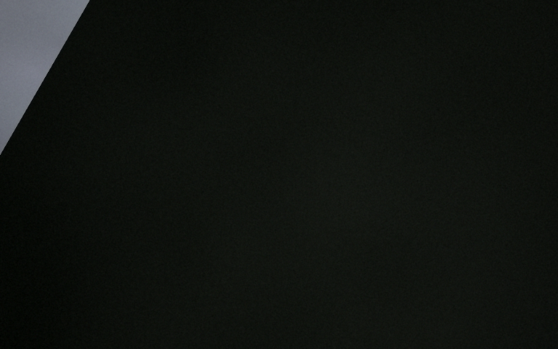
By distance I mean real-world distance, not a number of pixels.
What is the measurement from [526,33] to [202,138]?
16.57 inches

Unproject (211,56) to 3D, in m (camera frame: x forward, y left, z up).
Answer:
(2.080, 0.085, 0.148)

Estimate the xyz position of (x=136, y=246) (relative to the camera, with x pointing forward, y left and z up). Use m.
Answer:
(2.031, 0.174, -0.088)

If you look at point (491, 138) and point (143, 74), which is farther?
point (143, 74)

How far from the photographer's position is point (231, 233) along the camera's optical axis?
77.98 inches

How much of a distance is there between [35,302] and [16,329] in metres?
0.040

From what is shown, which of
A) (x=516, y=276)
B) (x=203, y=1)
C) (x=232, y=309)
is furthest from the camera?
(x=203, y=1)

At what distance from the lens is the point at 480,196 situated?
6.102 ft

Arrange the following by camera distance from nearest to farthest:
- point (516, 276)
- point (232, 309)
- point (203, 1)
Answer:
point (516, 276)
point (232, 309)
point (203, 1)

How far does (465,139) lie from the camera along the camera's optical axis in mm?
1892

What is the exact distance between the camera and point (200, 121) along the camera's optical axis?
2054 millimetres

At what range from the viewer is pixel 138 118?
6.874ft

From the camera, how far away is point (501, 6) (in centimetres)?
193.0

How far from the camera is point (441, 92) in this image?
1925 mm

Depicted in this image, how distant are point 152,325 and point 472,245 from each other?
40.6 cm

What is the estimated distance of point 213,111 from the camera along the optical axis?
2.051 meters

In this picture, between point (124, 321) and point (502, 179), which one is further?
point (124, 321)

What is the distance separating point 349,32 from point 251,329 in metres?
0.380

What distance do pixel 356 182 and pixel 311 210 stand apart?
0.063 metres

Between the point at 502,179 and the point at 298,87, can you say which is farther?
the point at 298,87

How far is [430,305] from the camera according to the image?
184.1 centimetres

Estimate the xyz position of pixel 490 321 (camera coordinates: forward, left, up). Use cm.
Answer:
(180.5, -23.0, -16.0)

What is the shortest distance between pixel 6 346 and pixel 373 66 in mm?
574
